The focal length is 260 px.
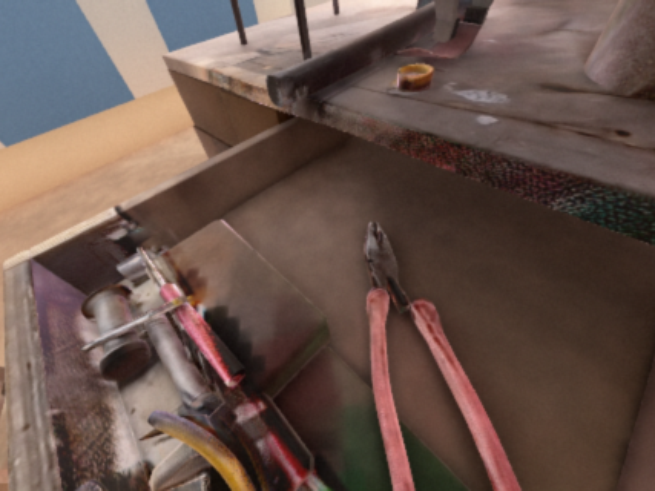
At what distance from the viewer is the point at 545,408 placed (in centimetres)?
16.4

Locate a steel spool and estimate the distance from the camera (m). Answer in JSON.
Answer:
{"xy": [115, 306], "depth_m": 0.210}

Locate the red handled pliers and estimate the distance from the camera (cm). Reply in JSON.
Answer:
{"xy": [387, 272], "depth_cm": 22.3}

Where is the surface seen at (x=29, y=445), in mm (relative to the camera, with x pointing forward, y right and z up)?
(119, -141, -94)

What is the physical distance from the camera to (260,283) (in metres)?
0.21

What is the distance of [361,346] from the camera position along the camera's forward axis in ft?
0.65

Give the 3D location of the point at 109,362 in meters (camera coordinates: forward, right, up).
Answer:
(0.173, -0.148, -0.079)

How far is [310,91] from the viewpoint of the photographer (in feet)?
0.85

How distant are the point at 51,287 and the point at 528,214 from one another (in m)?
0.44

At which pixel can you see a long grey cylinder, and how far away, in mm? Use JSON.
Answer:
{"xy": [407, 31], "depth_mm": 317}

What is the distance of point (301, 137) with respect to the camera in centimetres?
34.9

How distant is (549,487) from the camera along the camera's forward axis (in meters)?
0.14

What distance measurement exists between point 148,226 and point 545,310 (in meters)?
0.36

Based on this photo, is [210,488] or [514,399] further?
[514,399]

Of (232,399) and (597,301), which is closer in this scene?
(232,399)

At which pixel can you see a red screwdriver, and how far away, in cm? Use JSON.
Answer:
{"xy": [235, 370], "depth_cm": 15.3}

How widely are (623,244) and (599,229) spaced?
2.1 cm

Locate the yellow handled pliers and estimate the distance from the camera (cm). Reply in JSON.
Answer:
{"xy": [164, 421], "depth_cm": 12.1}

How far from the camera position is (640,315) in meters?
0.20

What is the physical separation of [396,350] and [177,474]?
14.7 cm

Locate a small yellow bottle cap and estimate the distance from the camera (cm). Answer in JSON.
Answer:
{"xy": [413, 79], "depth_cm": 24.0}

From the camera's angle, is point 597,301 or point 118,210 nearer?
point 597,301

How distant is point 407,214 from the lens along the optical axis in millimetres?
289
